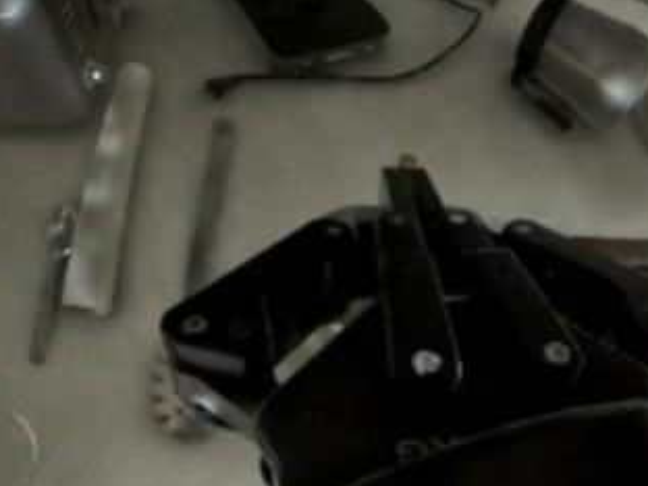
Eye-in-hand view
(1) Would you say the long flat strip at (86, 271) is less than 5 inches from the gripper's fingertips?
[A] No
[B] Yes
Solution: A
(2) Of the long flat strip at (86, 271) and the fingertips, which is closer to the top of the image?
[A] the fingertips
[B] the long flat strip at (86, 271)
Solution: A
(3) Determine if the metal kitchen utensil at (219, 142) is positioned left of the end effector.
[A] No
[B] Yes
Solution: B
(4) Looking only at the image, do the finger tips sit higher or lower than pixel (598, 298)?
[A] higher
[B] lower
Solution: A
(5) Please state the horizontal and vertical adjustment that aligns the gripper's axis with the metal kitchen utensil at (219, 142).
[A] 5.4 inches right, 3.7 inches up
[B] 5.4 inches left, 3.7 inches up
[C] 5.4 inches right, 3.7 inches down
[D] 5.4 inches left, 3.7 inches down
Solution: D
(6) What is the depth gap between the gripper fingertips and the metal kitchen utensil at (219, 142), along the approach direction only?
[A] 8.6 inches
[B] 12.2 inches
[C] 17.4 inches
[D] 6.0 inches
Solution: B
